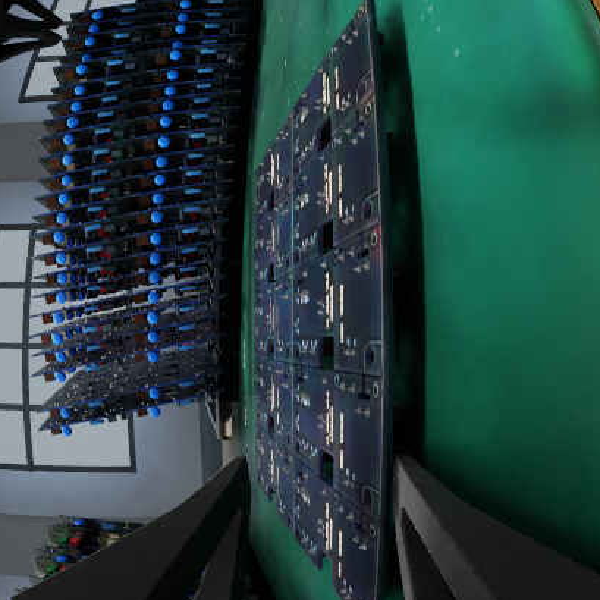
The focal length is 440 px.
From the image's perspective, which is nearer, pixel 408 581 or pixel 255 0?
pixel 408 581

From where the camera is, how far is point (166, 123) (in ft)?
1.064

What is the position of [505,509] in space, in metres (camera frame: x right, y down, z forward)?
(0.042, 0.043, 0.075)

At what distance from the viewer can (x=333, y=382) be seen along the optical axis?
139 mm

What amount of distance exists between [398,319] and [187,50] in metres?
0.330

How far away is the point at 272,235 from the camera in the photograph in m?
0.226

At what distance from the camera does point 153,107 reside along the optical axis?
330 millimetres

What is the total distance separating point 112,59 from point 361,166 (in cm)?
30.7

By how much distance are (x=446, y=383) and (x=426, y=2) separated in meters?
0.110

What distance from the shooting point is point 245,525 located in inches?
3.97

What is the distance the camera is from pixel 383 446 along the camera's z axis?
104mm

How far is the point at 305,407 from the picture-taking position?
6.51 inches

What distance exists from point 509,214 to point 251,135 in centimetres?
33.1

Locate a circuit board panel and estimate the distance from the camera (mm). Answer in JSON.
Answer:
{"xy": [310, 308], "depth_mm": 164}

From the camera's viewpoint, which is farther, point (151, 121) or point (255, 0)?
point (255, 0)

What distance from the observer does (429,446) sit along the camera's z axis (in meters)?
0.104

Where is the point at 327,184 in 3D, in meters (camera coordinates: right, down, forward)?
(0.010, -0.041, 0.149)

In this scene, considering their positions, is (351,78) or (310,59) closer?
(351,78)
